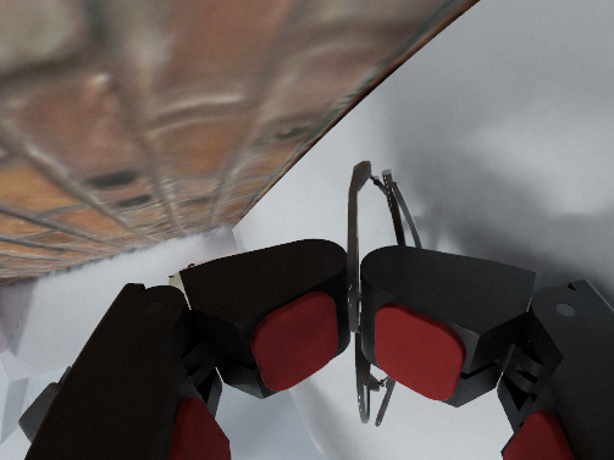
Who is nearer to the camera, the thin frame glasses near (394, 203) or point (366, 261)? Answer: point (366, 261)
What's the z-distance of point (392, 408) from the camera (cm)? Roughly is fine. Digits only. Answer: 26
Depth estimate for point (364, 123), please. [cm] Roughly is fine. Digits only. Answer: 18
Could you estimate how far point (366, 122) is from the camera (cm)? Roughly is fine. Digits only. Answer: 18
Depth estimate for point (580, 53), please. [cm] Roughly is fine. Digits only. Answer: 7
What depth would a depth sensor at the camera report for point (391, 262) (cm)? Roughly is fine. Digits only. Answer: 11
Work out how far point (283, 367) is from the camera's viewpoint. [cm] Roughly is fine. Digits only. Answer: 10
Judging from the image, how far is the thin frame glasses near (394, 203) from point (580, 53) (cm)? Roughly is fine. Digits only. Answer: 9
